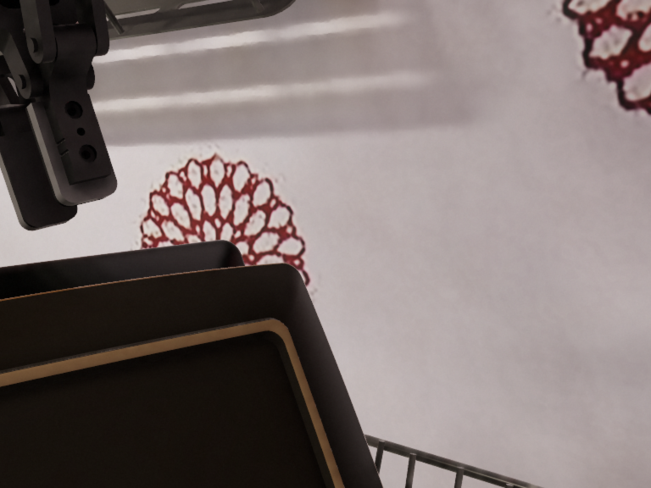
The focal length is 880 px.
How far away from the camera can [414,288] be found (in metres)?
0.583

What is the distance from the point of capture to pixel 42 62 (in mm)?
290

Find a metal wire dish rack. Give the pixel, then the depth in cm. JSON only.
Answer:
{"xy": [503, 480], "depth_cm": 35.1}

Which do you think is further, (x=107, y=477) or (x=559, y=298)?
(x=559, y=298)

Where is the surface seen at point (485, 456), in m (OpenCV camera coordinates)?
(0.104, 0.138, 0.570)

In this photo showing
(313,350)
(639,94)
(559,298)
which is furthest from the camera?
(559,298)

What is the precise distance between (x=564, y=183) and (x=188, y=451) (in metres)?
0.297

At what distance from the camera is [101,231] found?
2.449 feet

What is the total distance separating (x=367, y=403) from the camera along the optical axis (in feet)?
2.024

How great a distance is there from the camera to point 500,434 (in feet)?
1.843

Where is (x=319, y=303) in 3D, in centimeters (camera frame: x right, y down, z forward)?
(-0.4, 4.3, 62.9)

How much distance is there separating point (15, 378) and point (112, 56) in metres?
0.469

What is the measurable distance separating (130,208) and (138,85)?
10.0 centimetres

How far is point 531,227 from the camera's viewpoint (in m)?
0.530

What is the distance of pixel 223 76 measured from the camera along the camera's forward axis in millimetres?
649

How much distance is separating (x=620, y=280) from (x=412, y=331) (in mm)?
144

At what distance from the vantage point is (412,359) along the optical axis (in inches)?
23.30
